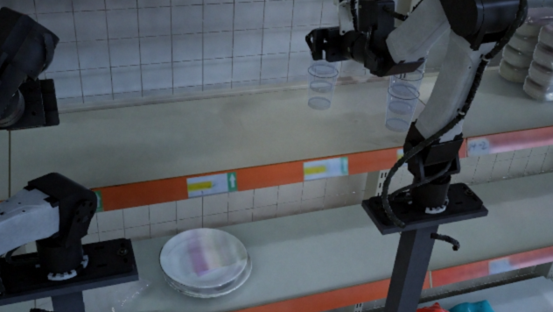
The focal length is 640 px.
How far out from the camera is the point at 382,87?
5.075ft

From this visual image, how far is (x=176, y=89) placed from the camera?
1.470 metres

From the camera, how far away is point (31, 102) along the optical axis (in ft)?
2.737

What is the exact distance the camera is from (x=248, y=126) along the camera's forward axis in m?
1.351

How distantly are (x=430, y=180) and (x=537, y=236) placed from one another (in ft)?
2.600

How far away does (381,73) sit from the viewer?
113.3 cm

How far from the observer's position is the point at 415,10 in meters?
1.032

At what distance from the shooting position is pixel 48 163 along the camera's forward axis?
3.913ft

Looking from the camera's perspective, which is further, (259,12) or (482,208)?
(259,12)

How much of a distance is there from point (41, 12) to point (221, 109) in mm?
415

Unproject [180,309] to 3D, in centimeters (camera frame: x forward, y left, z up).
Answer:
(141.3, 21.2, -34.0)

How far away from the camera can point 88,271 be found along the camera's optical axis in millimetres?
937

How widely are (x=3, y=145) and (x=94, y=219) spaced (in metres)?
0.415

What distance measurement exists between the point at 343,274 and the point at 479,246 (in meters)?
0.387

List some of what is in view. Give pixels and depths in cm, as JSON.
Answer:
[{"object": "drinking glass", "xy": [394, 116], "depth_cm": 134.9}]

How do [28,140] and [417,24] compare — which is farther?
[28,140]

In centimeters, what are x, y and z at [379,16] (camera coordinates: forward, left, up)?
(114.1, -18.4, 24.9)

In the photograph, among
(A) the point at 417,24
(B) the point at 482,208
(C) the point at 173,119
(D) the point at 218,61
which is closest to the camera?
(A) the point at 417,24
